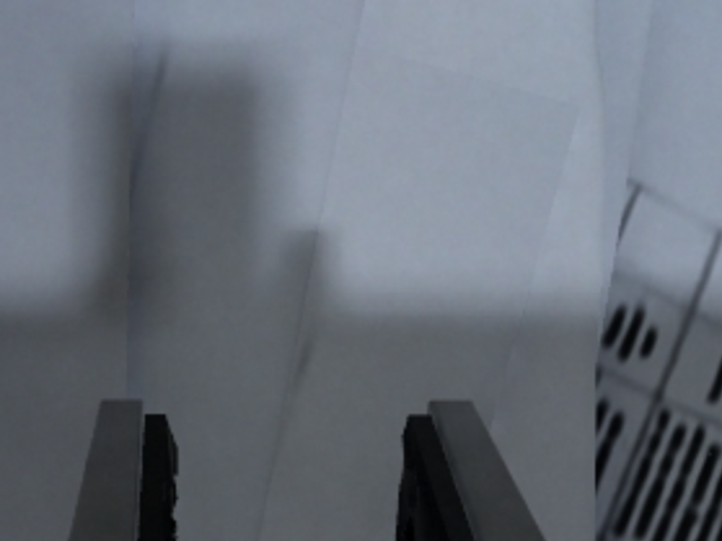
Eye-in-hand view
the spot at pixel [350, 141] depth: 226 millimeters.
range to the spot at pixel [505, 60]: 233 millimeters.
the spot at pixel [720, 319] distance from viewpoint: 228 millimeters.
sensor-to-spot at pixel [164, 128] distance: 224 millimeters.
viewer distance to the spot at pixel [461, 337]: 219 millimeters.
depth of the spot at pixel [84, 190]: 217 millimeters.
